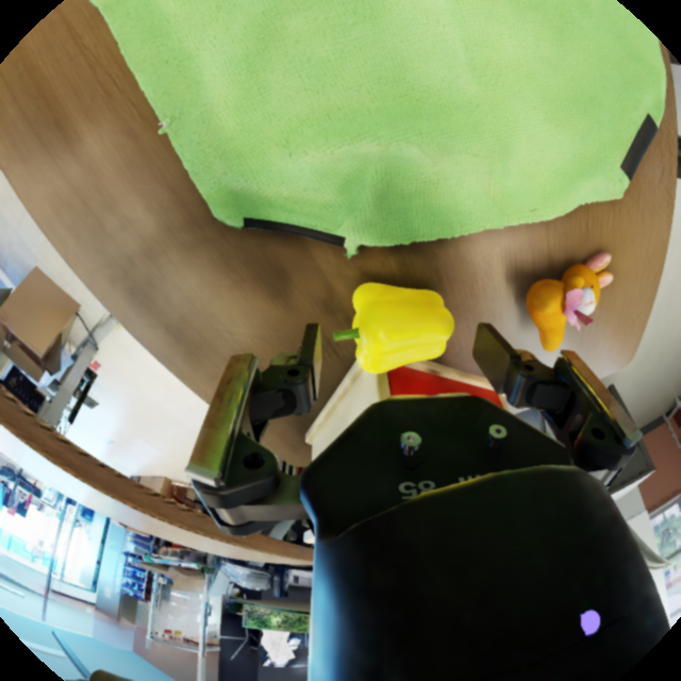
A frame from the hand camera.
As for point (129, 195) and the orange plush at (548, 315), the farther away is the orange plush at (548, 315).
The yellow bell pepper at (402, 337) has a depth from the camera of 0.152 meters.
The estimated distance from the orange plush at (548, 315) to the yellow bell pepper at (402, 337) is 0.103 meters.
The distance separating point (129, 195) and point (369, 631) is roughly 0.202 meters.
The distance between the lens and point (380, 442) is 0.082 meters.
The distance between the lens and point (369, 631) is 0.028 meters.
The range from the camera to point (121, 222) is 0.140 meters.
Measured from the camera, the closer of point (455, 38) and point (617, 532) is point (617, 532).
